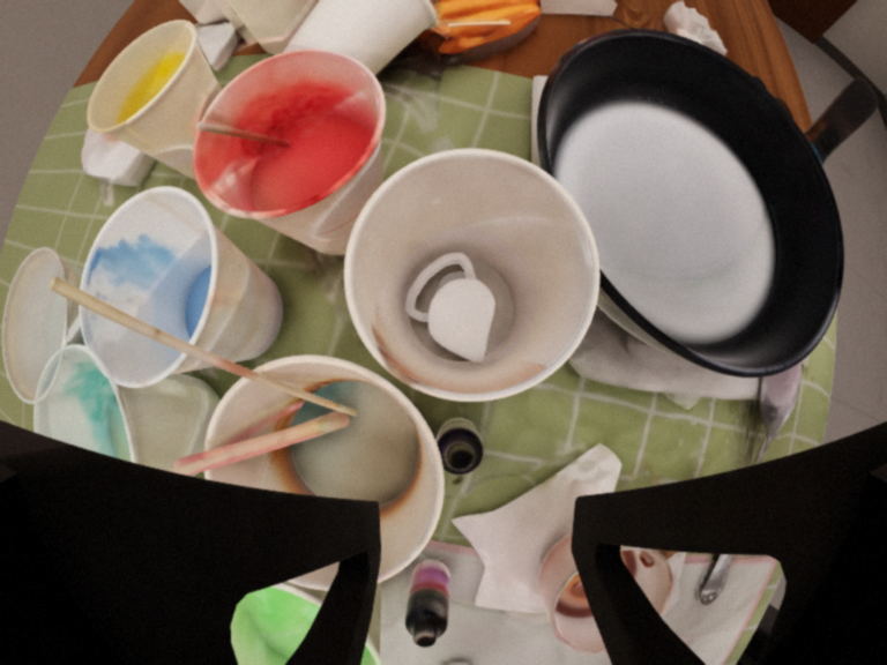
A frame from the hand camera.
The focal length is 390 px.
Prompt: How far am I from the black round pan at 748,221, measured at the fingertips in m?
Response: 0.230 m

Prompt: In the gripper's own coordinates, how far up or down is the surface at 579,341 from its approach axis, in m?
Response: up 0.044 m

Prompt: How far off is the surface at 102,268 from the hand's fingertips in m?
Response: 0.177 m

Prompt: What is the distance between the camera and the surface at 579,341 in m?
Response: 0.110 m

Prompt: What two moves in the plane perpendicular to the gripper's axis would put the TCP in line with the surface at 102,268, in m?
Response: left 0.156 m, up 0.075 m

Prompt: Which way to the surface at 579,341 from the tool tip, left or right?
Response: right

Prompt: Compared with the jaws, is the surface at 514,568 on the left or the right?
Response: right

